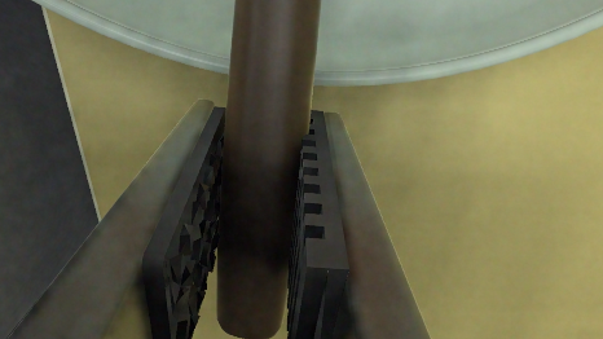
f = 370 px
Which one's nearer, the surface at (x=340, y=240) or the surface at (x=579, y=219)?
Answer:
The surface at (x=340, y=240).
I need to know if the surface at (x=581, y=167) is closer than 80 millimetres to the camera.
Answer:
No.
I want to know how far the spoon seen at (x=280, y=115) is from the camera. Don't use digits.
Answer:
Fifty-five millimetres.
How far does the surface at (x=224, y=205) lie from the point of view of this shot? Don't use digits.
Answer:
Sixty-two millimetres.
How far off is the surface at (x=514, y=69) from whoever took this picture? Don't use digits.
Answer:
One hundred millimetres.
